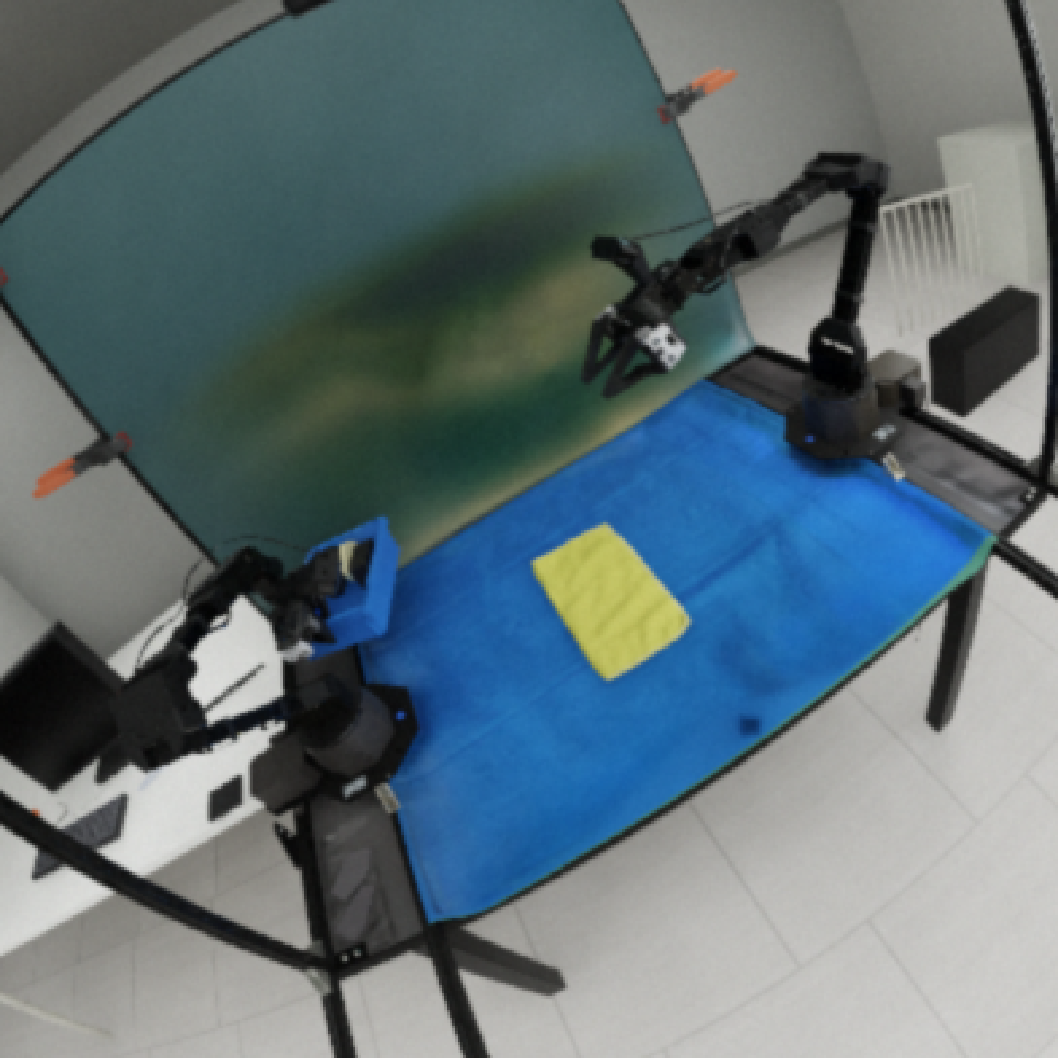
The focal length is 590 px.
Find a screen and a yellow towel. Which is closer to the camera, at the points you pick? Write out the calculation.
Screen: pixel (55, 736), depth ≈ 112.6 cm
Yellow towel: pixel (615, 588), depth ≈ 87.3 cm
Comparison: 87.3 < 112.6
Closer: yellow towel
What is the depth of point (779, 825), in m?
1.189
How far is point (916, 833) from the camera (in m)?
1.009
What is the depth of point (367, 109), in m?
0.712
